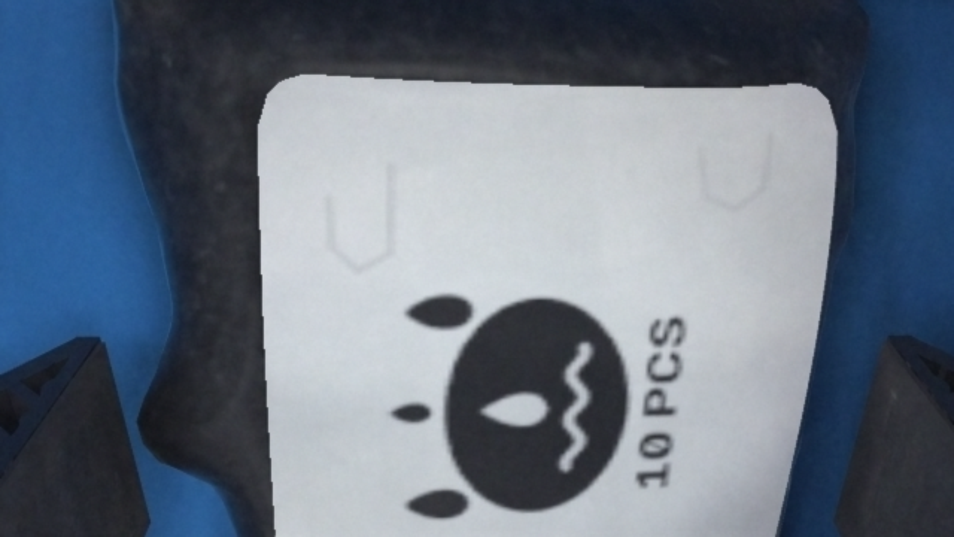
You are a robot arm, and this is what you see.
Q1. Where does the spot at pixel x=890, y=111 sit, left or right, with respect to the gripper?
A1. right

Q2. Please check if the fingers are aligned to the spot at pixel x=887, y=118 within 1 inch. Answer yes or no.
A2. no

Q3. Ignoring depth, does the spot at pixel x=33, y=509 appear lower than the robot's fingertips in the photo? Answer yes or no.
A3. yes

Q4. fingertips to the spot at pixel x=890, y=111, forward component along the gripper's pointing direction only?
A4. 9 millimetres

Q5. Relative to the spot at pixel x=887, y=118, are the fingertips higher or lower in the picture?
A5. lower

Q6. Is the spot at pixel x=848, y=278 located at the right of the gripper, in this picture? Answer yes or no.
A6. yes

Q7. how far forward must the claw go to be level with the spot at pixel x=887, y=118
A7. 9 millimetres

